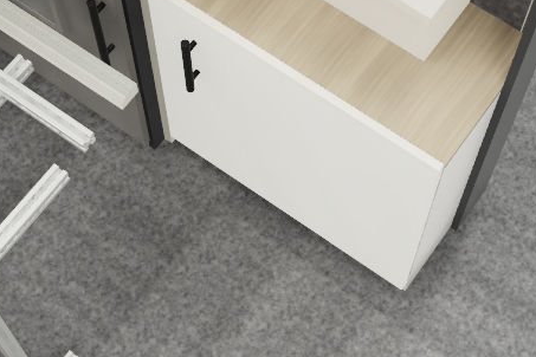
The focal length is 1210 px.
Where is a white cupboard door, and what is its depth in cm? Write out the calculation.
Location: (369, 222)
Edges: (157, 58), (423, 227)
Apparent span = √((423 - 157)² + (227 - 58)²) = 315 px
Real span ≈ 45.6 cm
Distance = focal length · real span / apparent span = 1210 · 45.6 / 315 = 175.2 cm
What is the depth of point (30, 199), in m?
1.345
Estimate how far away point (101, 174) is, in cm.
199.4
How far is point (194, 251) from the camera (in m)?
1.940
